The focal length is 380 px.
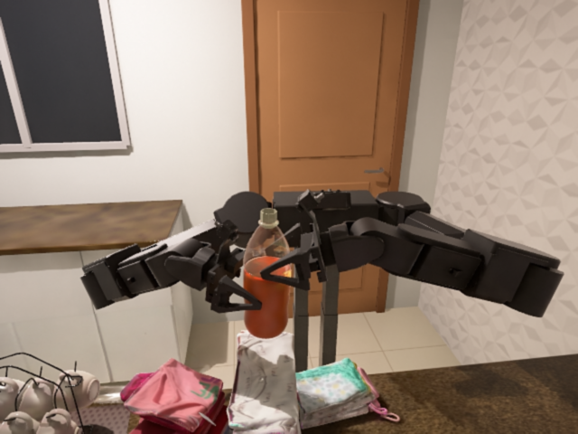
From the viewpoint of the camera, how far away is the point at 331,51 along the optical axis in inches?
79.45

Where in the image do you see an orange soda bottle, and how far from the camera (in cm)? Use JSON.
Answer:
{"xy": [266, 325], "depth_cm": 65.2}

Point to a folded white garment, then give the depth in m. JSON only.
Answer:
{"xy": [264, 396], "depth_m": 0.650}

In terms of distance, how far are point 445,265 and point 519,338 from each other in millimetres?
1451

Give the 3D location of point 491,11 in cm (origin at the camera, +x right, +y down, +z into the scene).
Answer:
(96.9, -98.2, 182.0)

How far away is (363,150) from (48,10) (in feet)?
5.720

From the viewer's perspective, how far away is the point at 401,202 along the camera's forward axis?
0.952 meters

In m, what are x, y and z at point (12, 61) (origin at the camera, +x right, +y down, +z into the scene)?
(-1.358, -0.760, 1.869)

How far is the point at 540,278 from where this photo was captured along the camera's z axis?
0.646 meters

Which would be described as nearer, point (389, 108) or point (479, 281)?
point (479, 281)

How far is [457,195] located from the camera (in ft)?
7.178

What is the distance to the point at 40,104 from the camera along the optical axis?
1954mm

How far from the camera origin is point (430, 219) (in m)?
0.880

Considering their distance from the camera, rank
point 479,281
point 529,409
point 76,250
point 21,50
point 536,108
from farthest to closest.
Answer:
point 21,50
point 76,250
point 536,108
point 529,409
point 479,281

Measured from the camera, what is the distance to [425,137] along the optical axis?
229.6cm

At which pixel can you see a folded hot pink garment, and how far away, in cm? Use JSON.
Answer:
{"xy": [139, 381], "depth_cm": 67.0}

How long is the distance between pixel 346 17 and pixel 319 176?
856 millimetres

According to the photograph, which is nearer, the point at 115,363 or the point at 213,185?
the point at 115,363

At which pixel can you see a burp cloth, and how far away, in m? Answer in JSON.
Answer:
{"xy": [332, 389], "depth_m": 0.844}

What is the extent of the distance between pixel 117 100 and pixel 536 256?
6.495ft

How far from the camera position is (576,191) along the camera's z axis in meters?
1.405
